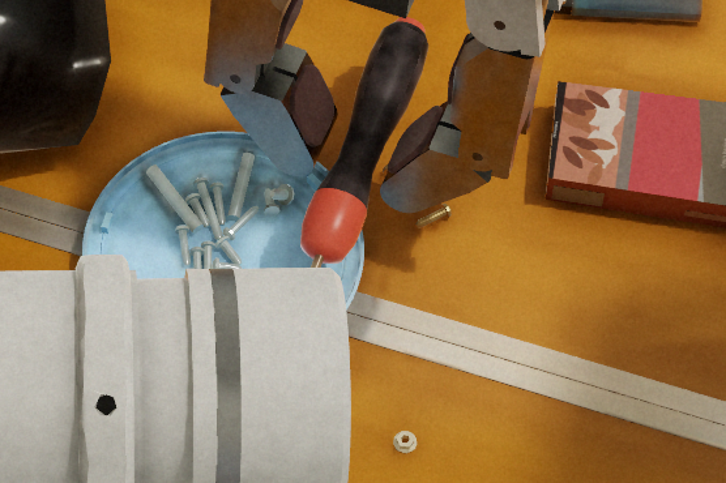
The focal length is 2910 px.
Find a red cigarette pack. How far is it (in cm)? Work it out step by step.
Position in the image: (684, 135)
Edge pixels: (634, 213), (649, 92)
Size in the image = √((649 - 634)² + (213 - 92)²) = 122 px
True size ≈ 5.6 cm
Depth = focal length · true size / size in the image = 2910 · 5.6 / 122 = 133.6 cm
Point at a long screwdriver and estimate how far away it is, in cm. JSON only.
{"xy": [380, 106], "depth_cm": 129.5}
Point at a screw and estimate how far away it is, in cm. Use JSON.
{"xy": [203, 192], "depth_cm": 132.4}
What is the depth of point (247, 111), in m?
1.274
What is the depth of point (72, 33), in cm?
128.2
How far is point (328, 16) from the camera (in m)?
1.375
